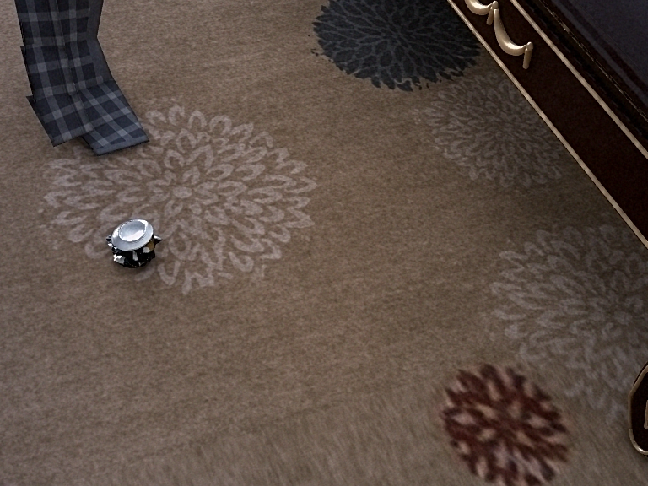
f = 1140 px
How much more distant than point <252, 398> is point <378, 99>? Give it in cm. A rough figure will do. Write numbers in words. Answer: forty-eight centimetres
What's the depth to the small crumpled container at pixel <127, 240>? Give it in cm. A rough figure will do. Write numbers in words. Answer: one hundred seventy-one centimetres
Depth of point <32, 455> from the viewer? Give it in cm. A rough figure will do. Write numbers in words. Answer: one hundred fifty centimetres
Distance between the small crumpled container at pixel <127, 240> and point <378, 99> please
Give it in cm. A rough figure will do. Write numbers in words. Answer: sixty centimetres
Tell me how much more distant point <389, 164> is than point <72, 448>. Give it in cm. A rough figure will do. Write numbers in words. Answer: forty-five centimetres
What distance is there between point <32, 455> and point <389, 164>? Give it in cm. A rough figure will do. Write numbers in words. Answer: eighty centimetres
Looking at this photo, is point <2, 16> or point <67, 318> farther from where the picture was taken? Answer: point <2, 16>
